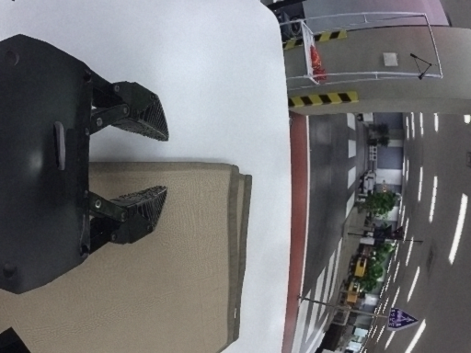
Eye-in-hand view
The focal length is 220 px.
Per the end effector's camera, does it need to go up or down to point at pixel (247, 275)? Reply in plain English. -> In the wrist camera frame, the gripper points at pixel (247, 275) by going down.
In the gripper's own frame, where vertically is pixel (201, 8) compared with the gripper's line of pointing? [inches] Reply in plain English. -> Relative to where the jaws point in the wrist view, pixel (201, 8) is 8.8 inches up.
gripper-frame offset to pixel (262, 171)? [inches] Reply in plain English. -> The TCP reaches pixel (262, 171) after a tool-frame translation of 3.7 inches right, 0.5 inches down and 7.4 inches forward.
Should the jaws be shifted right to match up with pixel (201, 8)? Return a boolean. -> True
